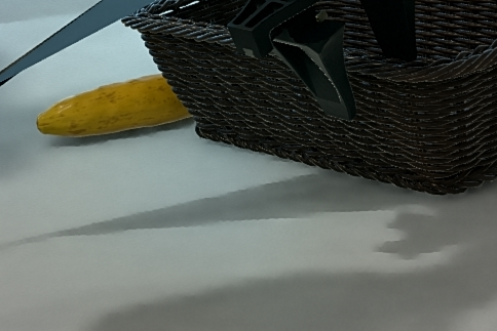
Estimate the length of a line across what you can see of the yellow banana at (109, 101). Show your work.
Actual span ≈ 3.4 cm
Edge pixels: (106, 84), (117, 132)
Apparent span = √((117 − 106)² + (132 − 84)²) = 49 px
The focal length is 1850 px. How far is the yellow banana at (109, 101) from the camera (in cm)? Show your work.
Distance = focal length × actual span ÷ apparent span = 1850 × 3.4 ÷ 49 = 128.4 cm
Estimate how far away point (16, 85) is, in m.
1.419
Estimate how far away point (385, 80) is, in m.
1.056
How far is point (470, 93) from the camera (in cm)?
105.5
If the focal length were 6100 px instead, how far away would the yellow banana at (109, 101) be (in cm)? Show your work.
Distance = focal length × actual span ÷ apparent span = 6100 × 3.4 ÷ 49 = 423.3 cm
